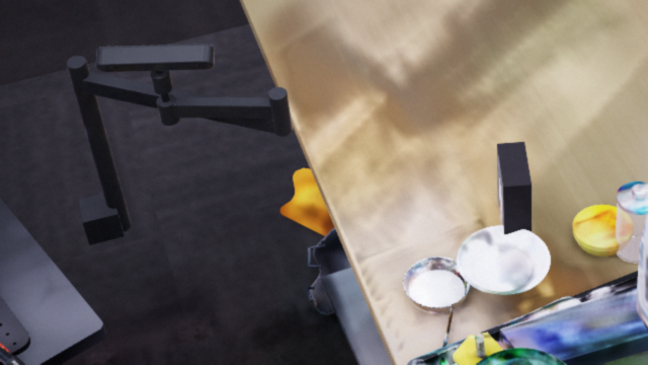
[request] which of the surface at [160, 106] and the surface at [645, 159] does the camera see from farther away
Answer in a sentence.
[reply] I think the surface at [645, 159].
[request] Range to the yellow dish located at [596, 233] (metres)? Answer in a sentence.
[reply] Its depth is about 2.24 metres.
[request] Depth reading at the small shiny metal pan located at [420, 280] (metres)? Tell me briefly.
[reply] 2.25 metres, roughly.
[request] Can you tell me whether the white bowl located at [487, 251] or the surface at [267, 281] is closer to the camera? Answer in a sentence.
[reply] I'd say the white bowl located at [487, 251].
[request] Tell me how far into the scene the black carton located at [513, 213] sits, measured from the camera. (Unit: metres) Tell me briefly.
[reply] 2.21 metres or so.
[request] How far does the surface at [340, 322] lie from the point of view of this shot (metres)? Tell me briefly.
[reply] Roughly 2.97 metres from the viewpoint.
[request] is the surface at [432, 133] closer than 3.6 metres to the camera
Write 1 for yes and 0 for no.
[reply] 1
